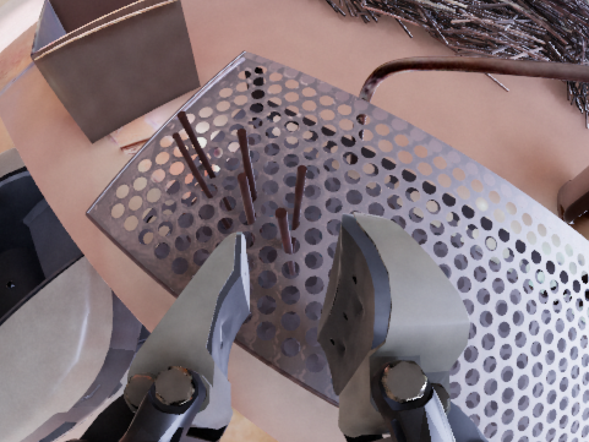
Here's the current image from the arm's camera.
the long grey perforated panel at pixel (x=516, y=355) to the cardboard box at pixel (x=103, y=58) straight line = 333 millimetres
camera-to-spot at (x=11, y=277) distance = 467 millimetres
real distance the spot at (x=222, y=307) to the spot at (x=92, y=299) = 469 millimetres
depth at the cardboard box at pixel (x=103, y=58) = 200 millimetres
the long grey perforated panel at pixel (x=516, y=355) camera distance = 116 millimetres
direct distance the spot at (x=217, y=435)–the spot at (x=134, y=9) = 263 millimetres
